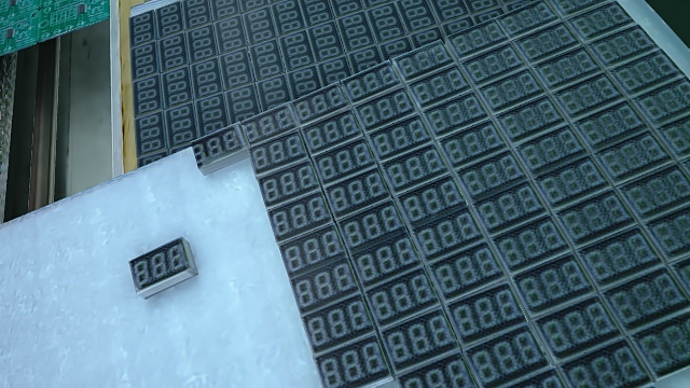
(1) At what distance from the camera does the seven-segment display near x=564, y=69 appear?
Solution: Roughly 217 mm.
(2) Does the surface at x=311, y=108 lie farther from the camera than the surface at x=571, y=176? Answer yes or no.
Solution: Yes.
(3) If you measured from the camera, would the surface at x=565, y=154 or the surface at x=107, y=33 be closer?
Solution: The surface at x=565, y=154.
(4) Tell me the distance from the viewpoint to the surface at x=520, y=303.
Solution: Roughly 184 mm.
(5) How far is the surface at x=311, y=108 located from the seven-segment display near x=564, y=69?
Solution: Roughly 104 mm.
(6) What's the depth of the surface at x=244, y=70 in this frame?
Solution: Roughly 270 mm.
